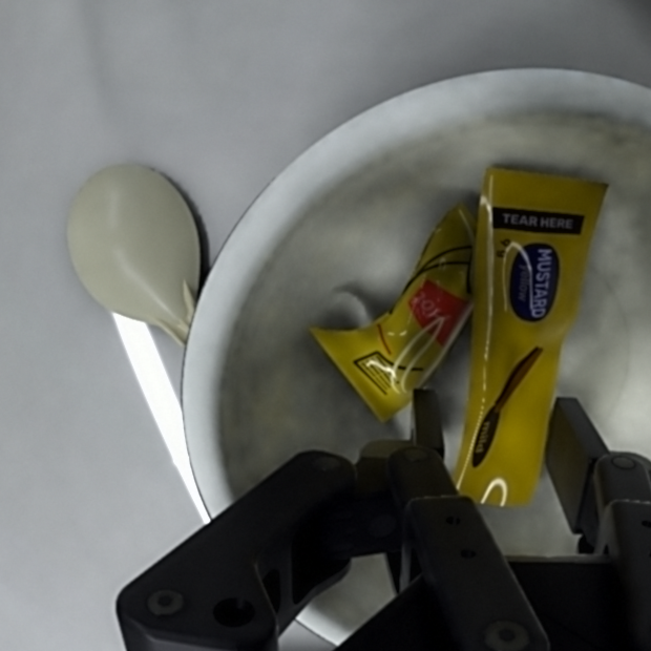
[INFO] how much farther the cream plastic spoon located at (x=113, y=258) is than the yellow packet located at (x=546, y=268): 1 inch.
[INFO] pixel (x=614, y=237) camera distance: 6 inches.
[INFO] sensor-to-pixel (x=104, y=448) distance: 8 inches.
[INFO] pixel (x=486, y=37) z distance from camera: 6 inches.
[INFO] sensor-to-pixel (x=156, y=170) distance: 7 inches.
